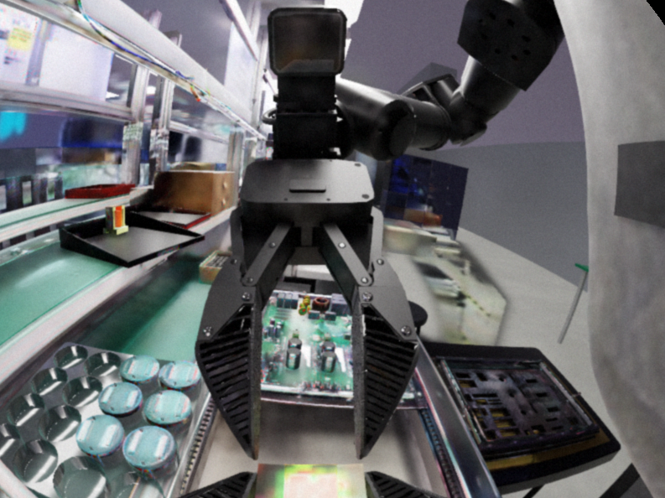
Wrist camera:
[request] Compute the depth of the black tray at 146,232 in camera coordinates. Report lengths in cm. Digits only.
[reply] 46.1
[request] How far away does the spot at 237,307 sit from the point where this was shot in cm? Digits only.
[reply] 13.1
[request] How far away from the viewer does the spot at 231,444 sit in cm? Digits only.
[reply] 38.7
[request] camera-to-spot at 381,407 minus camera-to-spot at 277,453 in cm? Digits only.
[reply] -28.1
